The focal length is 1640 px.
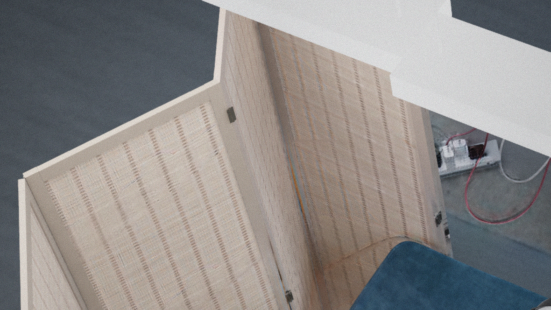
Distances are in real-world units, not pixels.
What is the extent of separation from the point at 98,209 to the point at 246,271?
53.9cm

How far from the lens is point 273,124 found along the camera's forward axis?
4351 millimetres

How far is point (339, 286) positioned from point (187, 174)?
131.7 centimetres

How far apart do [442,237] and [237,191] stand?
0.711 m

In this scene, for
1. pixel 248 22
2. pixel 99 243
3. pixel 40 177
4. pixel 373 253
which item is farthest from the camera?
pixel 373 253

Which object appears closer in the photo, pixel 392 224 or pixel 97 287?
pixel 97 287

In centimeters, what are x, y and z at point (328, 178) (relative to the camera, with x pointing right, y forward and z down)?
(14.6, 452.3, 6.5)

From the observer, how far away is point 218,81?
3.611 metres

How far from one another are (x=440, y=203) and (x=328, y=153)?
369 millimetres

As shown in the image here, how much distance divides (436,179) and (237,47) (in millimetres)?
644

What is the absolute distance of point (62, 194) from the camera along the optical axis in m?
3.619

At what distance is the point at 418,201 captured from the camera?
14.010ft

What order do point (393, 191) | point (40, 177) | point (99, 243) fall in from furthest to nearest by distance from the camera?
point (393, 191)
point (99, 243)
point (40, 177)

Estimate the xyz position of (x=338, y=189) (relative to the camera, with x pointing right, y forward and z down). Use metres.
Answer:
(0.175, 4.530, 0.094)

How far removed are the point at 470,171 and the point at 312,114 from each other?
50.80 inches

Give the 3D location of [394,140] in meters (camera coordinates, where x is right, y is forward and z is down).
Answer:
(0.297, 4.113, -0.036)

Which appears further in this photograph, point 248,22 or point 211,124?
point 248,22

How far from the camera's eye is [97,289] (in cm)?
387.9

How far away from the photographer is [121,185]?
3.685 metres

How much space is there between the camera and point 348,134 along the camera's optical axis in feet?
13.992

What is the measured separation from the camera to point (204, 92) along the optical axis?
3609mm

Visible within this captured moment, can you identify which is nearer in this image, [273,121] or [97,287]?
[97,287]

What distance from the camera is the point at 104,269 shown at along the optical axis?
12.616 ft
